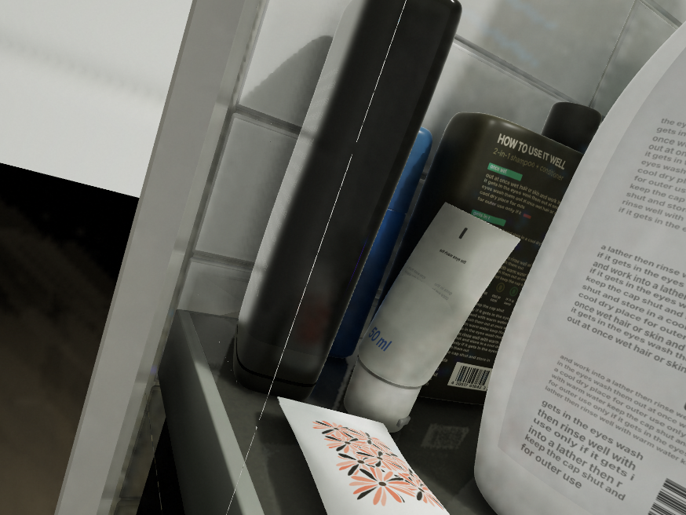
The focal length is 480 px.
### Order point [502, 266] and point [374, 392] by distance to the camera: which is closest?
point [374, 392]

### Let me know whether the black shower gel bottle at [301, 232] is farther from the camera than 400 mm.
No.

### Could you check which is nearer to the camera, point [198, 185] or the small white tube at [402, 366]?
small white tube at [402, 366]

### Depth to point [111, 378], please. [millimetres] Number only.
254

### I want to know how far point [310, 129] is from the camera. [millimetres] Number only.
196

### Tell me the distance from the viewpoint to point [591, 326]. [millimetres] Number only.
159

